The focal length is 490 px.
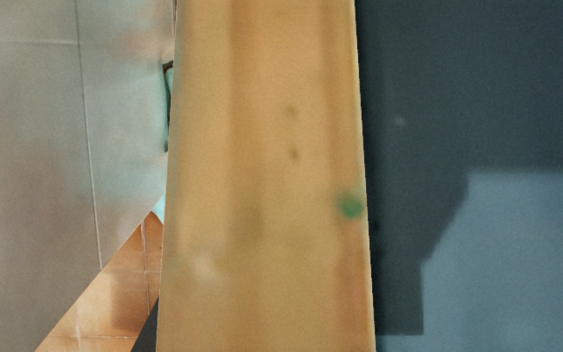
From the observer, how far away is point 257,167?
8.6cm

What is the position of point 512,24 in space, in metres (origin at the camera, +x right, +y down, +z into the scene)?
(0.060, -0.039, 0.127)

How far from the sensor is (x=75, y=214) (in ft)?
2.062

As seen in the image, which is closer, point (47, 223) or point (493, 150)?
point (493, 150)

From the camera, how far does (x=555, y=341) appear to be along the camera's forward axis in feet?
0.346

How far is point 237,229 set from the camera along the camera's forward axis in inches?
3.25

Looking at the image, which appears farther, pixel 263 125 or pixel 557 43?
pixel 557 43

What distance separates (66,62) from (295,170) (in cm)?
59.3

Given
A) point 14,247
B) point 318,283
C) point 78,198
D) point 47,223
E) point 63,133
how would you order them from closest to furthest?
point 318,283 < point 14,247 < point 47,223 < point 63,133 < point 78,198

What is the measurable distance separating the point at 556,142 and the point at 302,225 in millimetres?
74

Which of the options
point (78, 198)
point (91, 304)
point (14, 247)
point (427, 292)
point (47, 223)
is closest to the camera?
point (427, 292)

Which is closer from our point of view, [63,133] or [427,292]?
[427,292]

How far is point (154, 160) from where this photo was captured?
1.011m

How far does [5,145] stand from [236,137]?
461mm

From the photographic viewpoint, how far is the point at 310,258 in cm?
8.2

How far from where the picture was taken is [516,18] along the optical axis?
0.128 meters

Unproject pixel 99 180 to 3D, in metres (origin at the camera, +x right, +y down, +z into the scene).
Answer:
(-0.264, 0.007, 0.712)

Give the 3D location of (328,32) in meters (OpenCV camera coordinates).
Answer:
(0.009, -0.028, 0.094)

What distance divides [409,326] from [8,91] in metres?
0.483

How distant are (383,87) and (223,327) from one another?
7.2 centimetres

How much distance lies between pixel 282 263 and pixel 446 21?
0.083 m

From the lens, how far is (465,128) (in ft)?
0.390

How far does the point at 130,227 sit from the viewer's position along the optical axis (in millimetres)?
858
